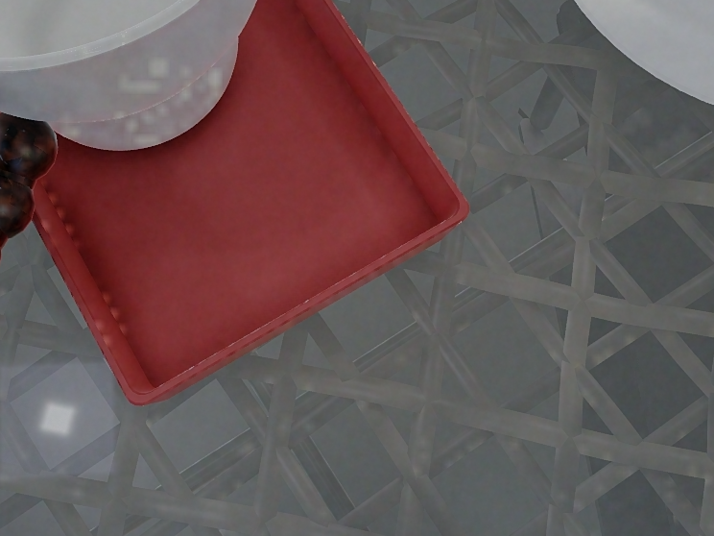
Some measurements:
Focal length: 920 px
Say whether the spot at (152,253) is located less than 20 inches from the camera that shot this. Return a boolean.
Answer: true
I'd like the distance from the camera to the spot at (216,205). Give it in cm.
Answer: about 27.0 centimetres
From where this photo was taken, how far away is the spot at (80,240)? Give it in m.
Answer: about 0.267 metres
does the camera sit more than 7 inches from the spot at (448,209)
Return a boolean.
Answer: true
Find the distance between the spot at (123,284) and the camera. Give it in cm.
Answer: about 26.4 centimetres
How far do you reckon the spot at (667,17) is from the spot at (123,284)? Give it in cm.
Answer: about 18.2 centimetres
